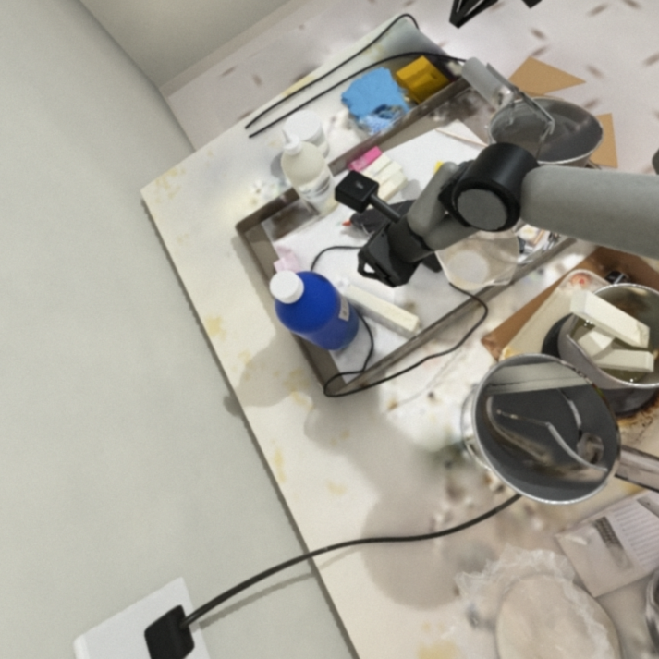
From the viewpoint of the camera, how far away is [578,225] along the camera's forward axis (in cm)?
26.8

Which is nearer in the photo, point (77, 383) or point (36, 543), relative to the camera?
point (36, 543)

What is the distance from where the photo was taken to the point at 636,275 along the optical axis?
0.557 meters

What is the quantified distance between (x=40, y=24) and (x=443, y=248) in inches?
55.80

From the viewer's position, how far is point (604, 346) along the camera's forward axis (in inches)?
16.66

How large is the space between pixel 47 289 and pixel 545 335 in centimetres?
67.4

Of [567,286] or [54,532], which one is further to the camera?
[567,286]

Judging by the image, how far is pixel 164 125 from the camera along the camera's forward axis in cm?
180.7

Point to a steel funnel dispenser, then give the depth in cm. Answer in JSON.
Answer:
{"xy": [525, 442], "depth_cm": 46.9}

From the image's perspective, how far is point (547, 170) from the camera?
0.277 metres

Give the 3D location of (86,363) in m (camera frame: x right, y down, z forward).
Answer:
(-0.276, 0.031, 0.486)

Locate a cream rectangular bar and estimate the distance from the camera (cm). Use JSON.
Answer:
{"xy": [359, 296], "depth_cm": 67.3}

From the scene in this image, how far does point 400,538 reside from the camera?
1.928ft

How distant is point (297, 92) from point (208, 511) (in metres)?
0.845

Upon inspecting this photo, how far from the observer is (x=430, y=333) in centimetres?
62.4

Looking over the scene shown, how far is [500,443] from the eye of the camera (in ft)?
1.535

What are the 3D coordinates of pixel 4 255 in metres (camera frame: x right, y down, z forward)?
(-0.367, -0.093, 0.469)

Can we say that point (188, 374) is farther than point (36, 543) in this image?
Yes

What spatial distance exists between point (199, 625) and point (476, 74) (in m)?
0.722
